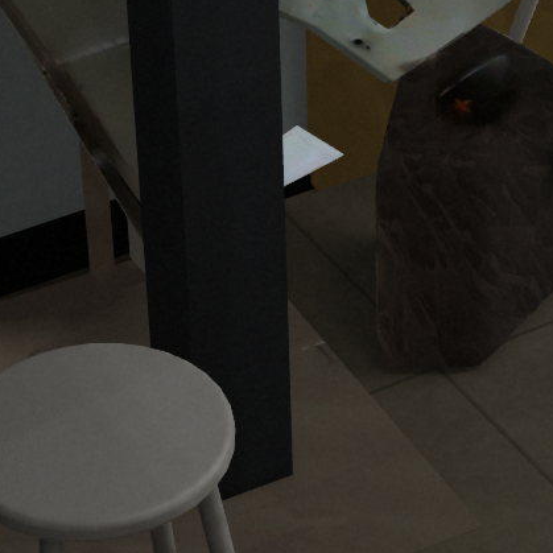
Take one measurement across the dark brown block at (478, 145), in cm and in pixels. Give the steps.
Real span ≈ 49.4 cm
Opposite edges: (467, 366), (484, 25)
Span in the image = sqrt((484 - 467)^2 + (366 - 25)^2) = 341 px
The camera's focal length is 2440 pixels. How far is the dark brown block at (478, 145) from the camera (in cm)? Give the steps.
Depth = focal length * real span / span in the image = 2440 * 49.4 / 341 = 353.5 cm
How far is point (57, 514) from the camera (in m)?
2.63
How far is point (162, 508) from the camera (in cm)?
264.6
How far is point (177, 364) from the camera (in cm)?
284.6
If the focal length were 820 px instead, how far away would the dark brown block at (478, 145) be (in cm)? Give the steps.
Depth = focal length * real span / span in the image = 820 * 49.4 / 341 = 118.8 cm
